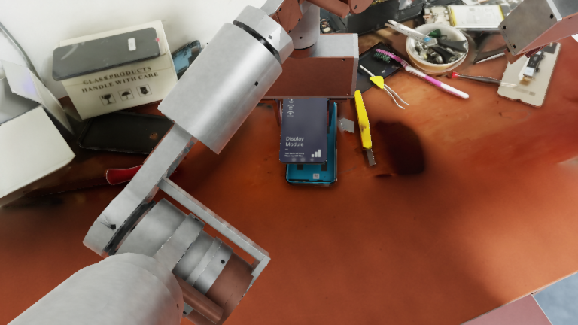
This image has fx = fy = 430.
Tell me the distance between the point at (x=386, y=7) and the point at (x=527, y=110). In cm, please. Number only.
31.3
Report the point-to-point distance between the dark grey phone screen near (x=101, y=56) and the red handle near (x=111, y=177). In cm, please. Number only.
19.7
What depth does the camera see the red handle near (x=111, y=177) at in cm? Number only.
70.0
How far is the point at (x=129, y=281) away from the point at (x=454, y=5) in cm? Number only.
82.1
